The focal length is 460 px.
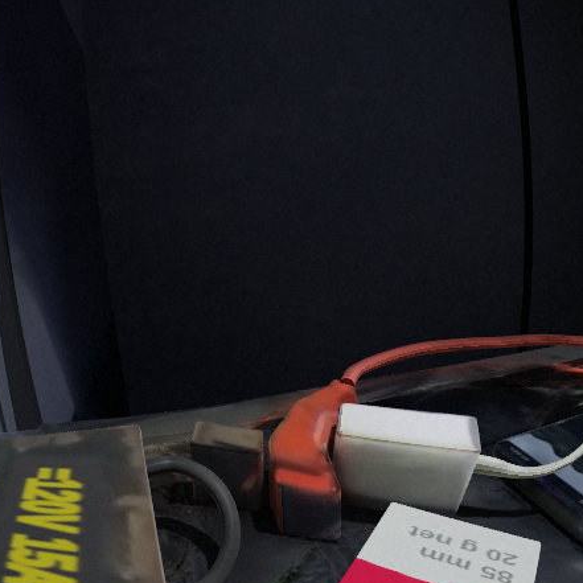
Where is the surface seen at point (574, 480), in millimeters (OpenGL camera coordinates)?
(130, -76, -167)

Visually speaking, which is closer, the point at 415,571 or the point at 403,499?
the point at 415,571

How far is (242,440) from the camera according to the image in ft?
0.587

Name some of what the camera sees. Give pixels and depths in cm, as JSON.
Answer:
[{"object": "white charging cable", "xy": [514, 471], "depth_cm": 16.3}, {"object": "orange extension cord", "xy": [310, 466], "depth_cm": 16.8}]

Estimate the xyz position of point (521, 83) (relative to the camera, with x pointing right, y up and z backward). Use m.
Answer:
(0.347, 0.315, -0.586)

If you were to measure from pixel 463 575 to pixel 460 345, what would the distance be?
0.179 metres

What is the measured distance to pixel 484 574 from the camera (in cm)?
11.0

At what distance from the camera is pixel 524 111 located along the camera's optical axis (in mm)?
595

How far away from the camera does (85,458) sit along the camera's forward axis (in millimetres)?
139

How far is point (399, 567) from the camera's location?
116mm

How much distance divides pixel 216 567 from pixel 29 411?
1.278 ft

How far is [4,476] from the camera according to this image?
0.403ft

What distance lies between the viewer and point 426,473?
6.44 inches

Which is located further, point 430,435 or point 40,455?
point 430,435

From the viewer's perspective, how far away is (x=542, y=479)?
171mm

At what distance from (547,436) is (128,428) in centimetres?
20.3

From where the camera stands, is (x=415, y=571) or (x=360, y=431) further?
(x=360, y=431)

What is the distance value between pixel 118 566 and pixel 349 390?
0.467ft
